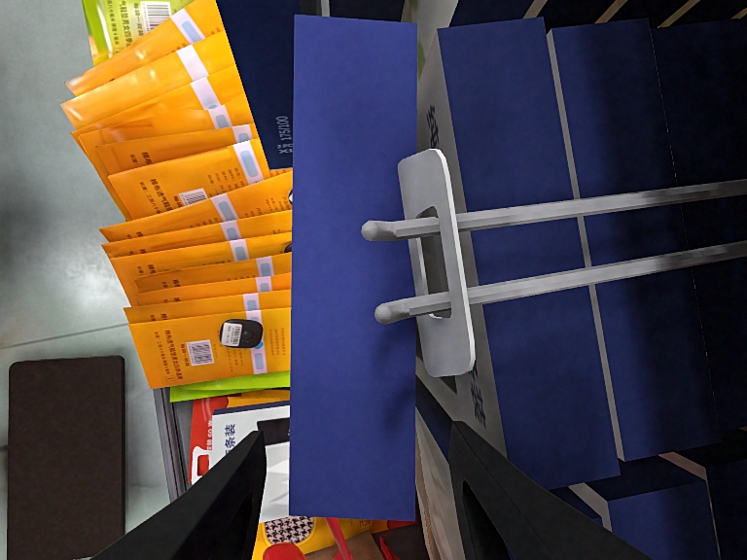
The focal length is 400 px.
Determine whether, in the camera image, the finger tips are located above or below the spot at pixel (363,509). above
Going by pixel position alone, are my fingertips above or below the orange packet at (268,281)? below
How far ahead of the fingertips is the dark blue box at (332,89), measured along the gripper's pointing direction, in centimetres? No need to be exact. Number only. 3
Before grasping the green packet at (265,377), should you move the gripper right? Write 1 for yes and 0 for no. 0
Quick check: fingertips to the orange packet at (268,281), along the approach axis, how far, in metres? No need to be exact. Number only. 0.34
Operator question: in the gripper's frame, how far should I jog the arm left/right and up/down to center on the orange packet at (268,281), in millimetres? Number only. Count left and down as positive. [103, 91]
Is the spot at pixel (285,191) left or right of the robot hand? left
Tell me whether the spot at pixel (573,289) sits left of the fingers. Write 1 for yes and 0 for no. 0
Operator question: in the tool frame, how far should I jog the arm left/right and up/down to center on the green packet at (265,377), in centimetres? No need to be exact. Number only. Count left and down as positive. [13, 23]
